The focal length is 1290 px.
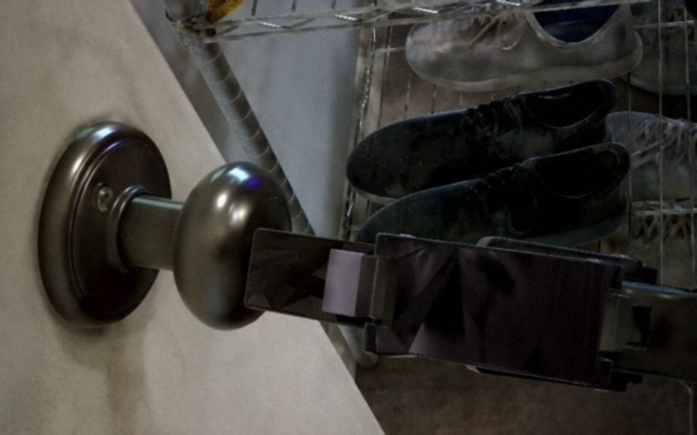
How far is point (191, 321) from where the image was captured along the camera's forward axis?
1.584ft

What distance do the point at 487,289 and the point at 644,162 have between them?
1150 mm

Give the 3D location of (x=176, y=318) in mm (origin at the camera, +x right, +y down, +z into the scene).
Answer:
(-63, 37, 472)

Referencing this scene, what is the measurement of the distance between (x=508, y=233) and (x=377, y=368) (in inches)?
10.23

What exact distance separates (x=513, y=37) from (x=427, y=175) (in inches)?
6.80

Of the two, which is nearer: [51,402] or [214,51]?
[51,402]

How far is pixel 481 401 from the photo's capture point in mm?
1374

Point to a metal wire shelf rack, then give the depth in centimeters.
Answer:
[211, 56], 99.7 centimeters

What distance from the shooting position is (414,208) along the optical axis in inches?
50.13

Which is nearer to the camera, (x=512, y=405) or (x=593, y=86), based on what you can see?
(x=593, y=86)

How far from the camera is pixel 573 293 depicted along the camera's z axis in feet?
0.941

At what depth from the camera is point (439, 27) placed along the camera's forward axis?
1.392 metres

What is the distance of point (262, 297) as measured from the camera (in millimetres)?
346

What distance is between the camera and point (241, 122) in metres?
1.065

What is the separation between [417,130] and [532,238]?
16.6cm

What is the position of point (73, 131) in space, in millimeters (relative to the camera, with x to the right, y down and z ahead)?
(-84, -26, 398)

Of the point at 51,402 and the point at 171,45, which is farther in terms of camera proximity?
the point at 171,45

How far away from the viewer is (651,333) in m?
0.310
